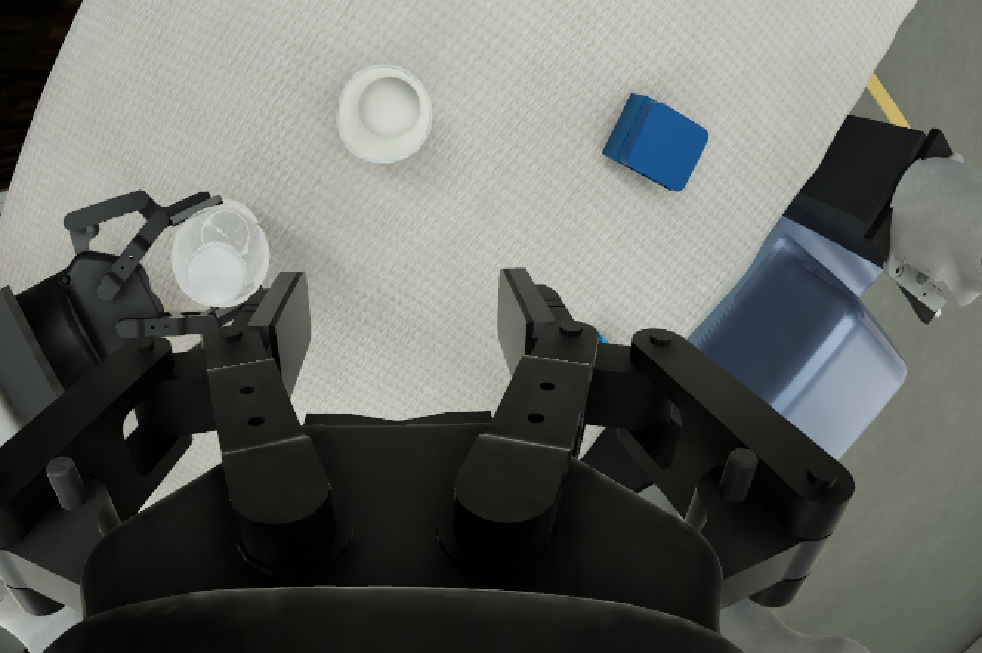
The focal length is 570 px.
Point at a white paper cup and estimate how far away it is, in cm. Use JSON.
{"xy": [382, 102], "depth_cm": 46.8}
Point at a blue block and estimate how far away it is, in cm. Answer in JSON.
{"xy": [649, 138], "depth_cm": 42.7}
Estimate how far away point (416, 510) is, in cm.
6.8
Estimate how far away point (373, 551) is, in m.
0.061
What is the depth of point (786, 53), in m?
0.460
